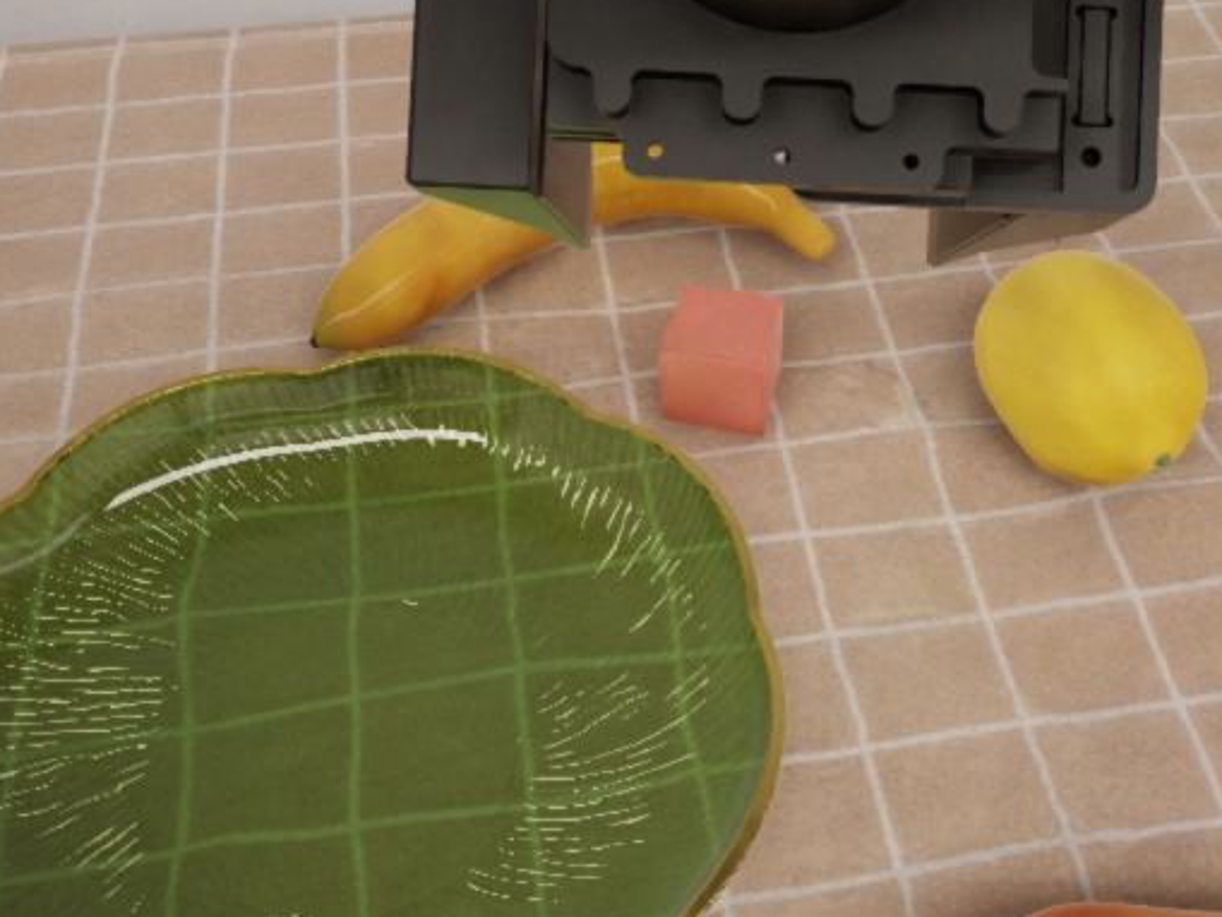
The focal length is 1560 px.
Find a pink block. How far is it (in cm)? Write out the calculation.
Location: (711, 346)
Opposite edges: (707, 427), (730, 290)
Span in the image = √((730 − 707)² + (427 − 290)²) = 139 px
Physical span ≈ 4.7 cm
Distance from the camera = focal length × physical span / span in the image = 1560 × 4.7 / 139 = 52.7 cm
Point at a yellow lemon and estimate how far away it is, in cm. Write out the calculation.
Location: (1115, 380)
Opposite edges: (1023, 264), (1158, 467)
Span in the image = √((1158 − 1023)² + (467 − 264)²) = 244 px
Physical span ≈ 7.9 cm
Distance from the camera = focal length × physical span / span in the image = 1560 × 7.9 / 244 = 50.5 cm
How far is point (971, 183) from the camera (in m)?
0.248
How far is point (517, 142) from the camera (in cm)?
25.9
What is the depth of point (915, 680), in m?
0.461
